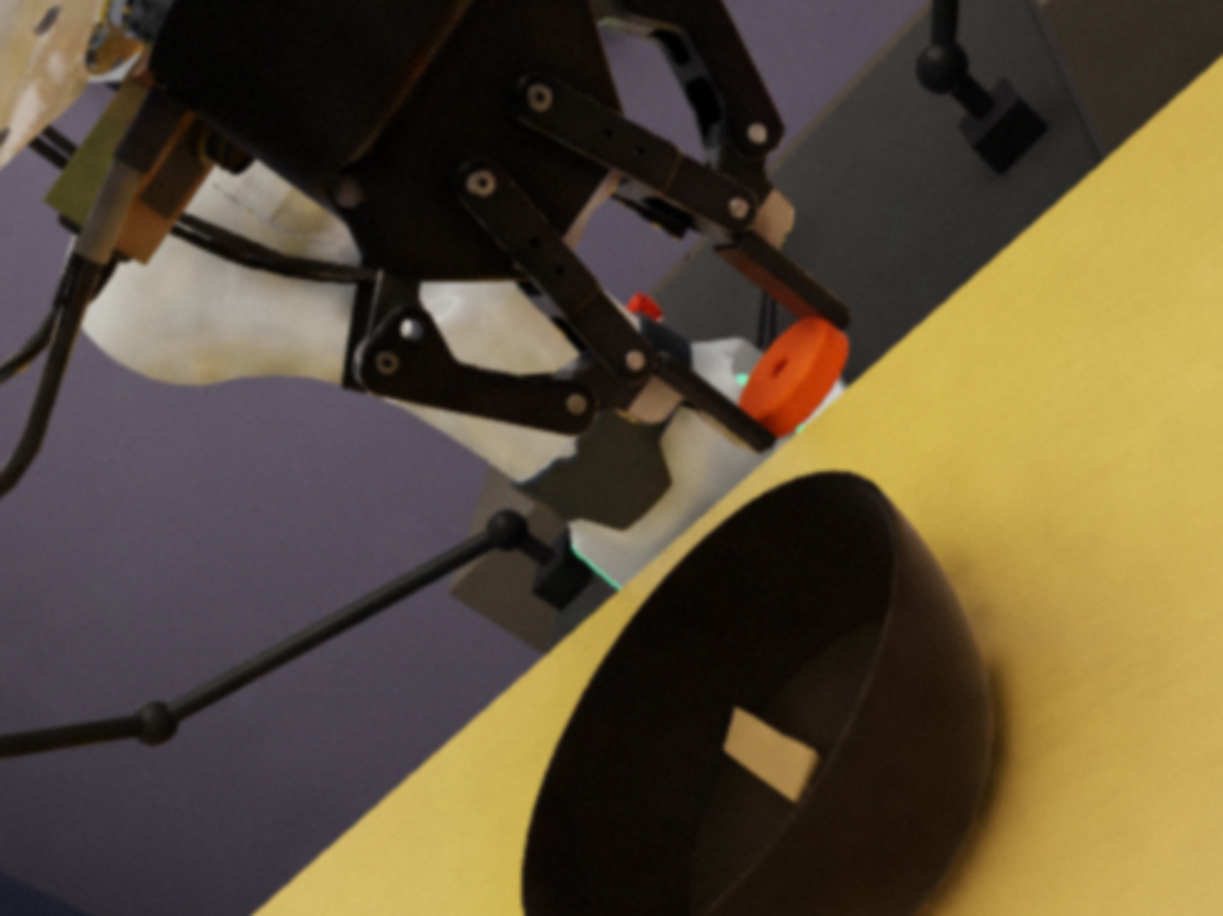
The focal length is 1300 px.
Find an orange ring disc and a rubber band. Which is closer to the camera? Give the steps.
Orange ring disc: at (774, 395), depth ≈ 34.8 cm
Rubber band: at (792, 774), depth ≈ 41.4 cm
Comparison: 34.8 < 41.4
Closer: orange ring disc
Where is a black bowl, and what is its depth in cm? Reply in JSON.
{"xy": [874, 692], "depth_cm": 31.8}
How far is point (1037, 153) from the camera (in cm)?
78.9
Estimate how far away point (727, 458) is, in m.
0.679
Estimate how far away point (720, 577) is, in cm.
46.1
